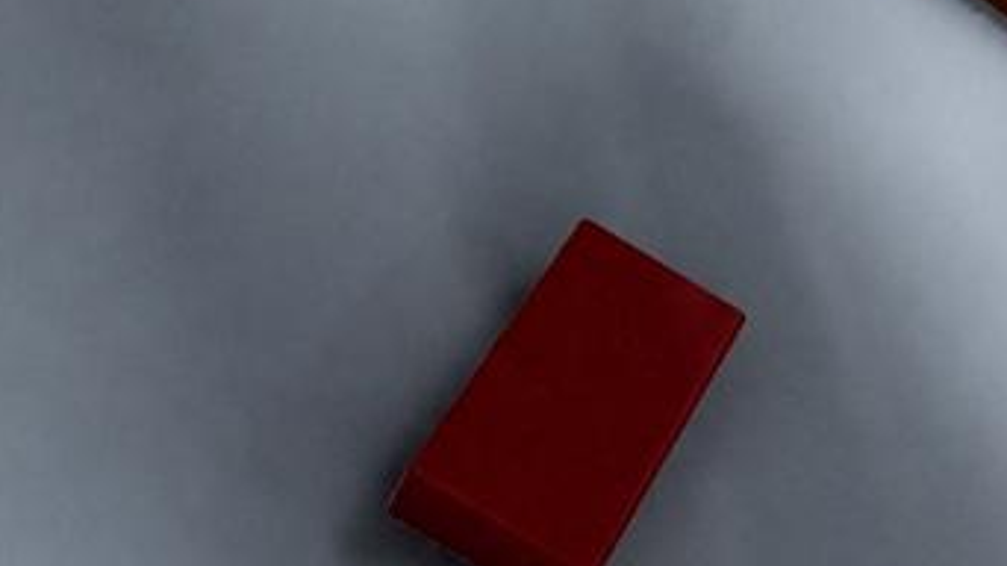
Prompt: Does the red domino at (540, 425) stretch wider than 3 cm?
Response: No.

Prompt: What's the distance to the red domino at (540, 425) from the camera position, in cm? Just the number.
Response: 23.9

